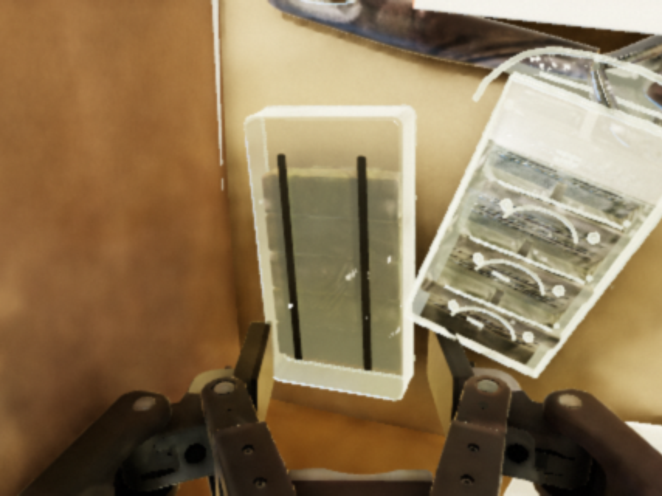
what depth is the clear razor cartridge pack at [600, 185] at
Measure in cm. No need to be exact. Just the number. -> 12
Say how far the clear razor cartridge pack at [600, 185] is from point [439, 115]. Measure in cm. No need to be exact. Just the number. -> 5
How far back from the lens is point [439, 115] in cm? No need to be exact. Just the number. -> 16
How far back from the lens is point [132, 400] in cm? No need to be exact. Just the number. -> 13
